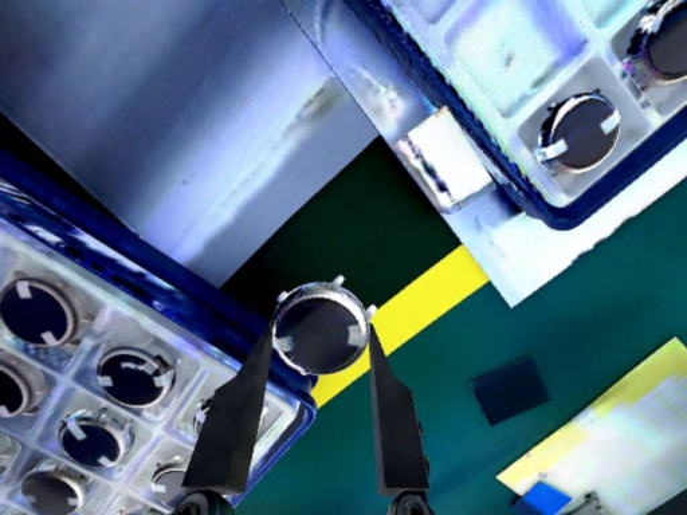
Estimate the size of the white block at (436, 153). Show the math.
Real span ≈ 5.8 cm
Edge pixels: (418, 124), (468, 205)
Apparent span = sqrt((468 - 418)^2 + (205 - 124)^2) = 95 px
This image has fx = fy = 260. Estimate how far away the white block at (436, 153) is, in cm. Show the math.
Depth = focal length * real span / apparent span = 260 * 5.8 / 95 = 15.9 cm
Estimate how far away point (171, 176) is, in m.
0.180
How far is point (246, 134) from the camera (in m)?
0.173
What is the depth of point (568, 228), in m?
0.161
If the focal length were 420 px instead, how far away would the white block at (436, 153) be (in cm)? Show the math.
Depth = focal length * real span / apparent span = 420 * 5.8 / 95 = 25.6 cm
